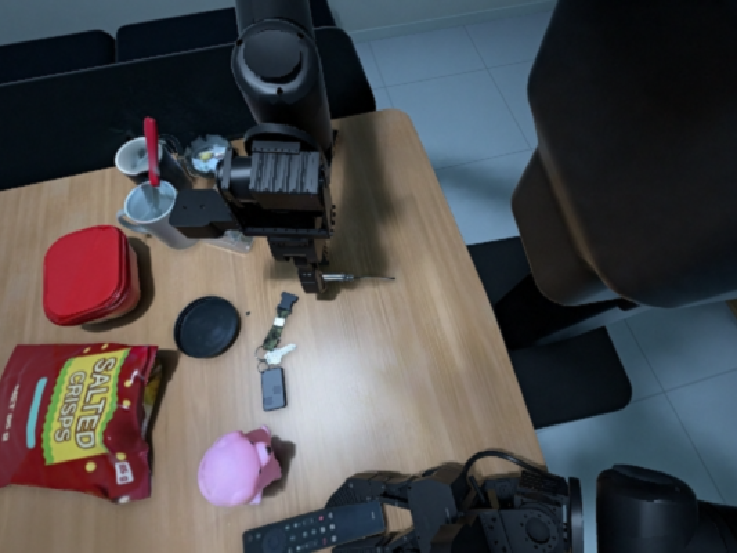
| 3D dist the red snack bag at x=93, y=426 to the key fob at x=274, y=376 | 231 mm |
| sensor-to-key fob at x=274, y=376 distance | 505 mm |
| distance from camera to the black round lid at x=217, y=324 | 549 mm |
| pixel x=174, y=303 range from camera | 568 mm |
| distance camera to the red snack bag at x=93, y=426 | 455 mm |
